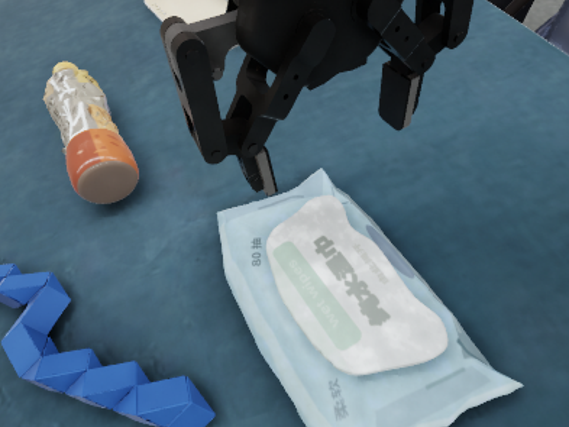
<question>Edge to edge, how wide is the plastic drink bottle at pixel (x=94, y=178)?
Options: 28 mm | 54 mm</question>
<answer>54 mm</answer>
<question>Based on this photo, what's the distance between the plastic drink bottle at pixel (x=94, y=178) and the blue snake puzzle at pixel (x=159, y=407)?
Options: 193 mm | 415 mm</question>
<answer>193 mm</answer>
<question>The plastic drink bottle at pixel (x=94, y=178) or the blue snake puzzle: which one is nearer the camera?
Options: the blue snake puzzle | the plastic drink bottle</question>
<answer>the blue snake puzzle</answer>
